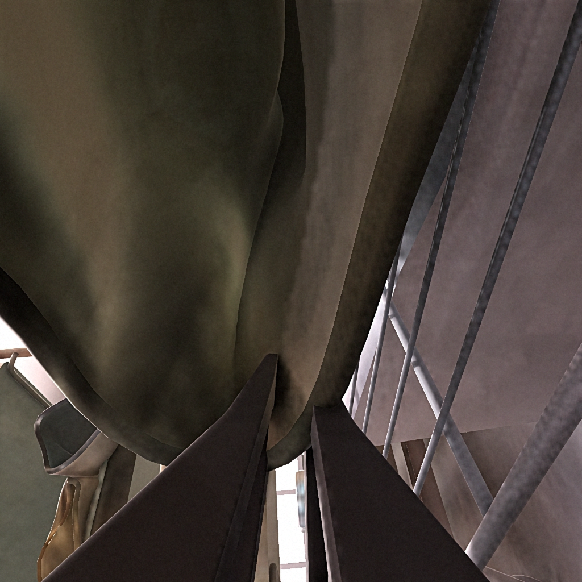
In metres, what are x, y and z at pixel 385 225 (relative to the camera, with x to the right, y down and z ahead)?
(0.013, -0.009, 0.053)

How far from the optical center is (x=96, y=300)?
93 mm

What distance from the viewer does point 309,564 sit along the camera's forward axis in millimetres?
84

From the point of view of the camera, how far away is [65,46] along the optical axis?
3.79 inches

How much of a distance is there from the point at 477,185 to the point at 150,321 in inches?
4.08

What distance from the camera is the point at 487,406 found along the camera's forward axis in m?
0.257

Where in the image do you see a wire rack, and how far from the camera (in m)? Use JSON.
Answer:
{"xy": [490, 531], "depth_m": 0.077}

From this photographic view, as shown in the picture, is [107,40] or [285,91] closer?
[107,40]

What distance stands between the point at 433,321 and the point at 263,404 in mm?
119

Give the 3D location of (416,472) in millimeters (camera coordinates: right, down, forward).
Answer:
(184, 267, 562)

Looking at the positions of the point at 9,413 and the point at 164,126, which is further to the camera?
the point at 9,413

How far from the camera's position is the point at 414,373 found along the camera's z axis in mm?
206

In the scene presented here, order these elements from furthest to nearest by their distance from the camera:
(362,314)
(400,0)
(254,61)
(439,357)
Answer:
(439,357) > (254,61) > (362,314) > (400,0)

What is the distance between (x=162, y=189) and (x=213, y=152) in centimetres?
4.1

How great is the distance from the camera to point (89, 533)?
1.617 feet

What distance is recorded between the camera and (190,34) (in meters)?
0.145

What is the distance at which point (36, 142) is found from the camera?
8.4cm

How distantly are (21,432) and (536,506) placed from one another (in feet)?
2.872
